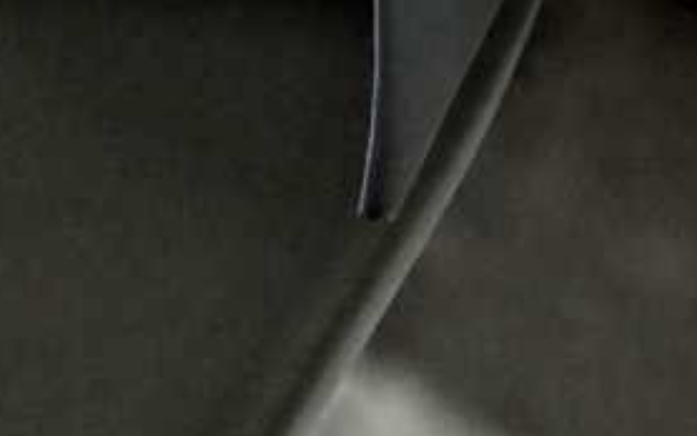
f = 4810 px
Q: The spot at pixel (56, 176) is how far from the camera? [cm]
A: 55.5cm
Q: The spot at pixel (78, 204) is how far from the camera? [cm]
A: 55.3cm
Q: The spot at pixel (269, 271) is how far from the camera? [cm]
A: 54.9cm
Q: The spot at pixel (8, 151) is how far from the camera? [cm]
A: 55.6cm
Q: The spot at pixel (126, 299) is how far from the camera? [cm]
A: 54.6cm
